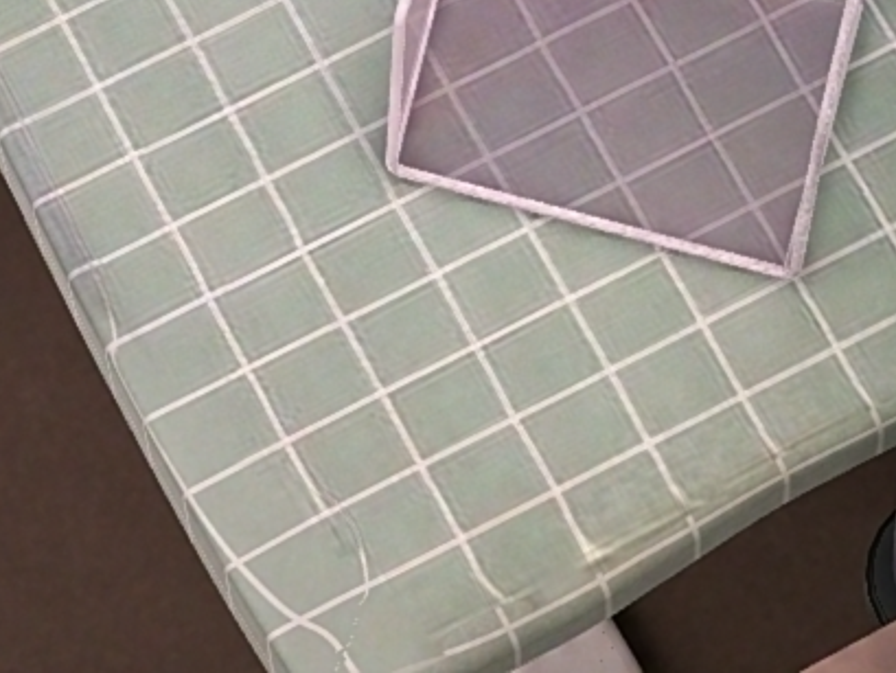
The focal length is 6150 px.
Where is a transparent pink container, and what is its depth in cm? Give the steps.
Location: (695, 141)
Edges: (398, 3), (834, 117)
Apparent size = sqrt((834 - 398)**2 + (117 - 3)**2) = 451 px
Actual size ~ 20.4 cm
Depth = focal length * actual size / apparent size = 6150 * 20.4 / 451 = 278.2 cm
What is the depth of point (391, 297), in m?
2.75
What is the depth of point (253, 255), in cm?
275.7
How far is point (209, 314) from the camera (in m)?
2.75
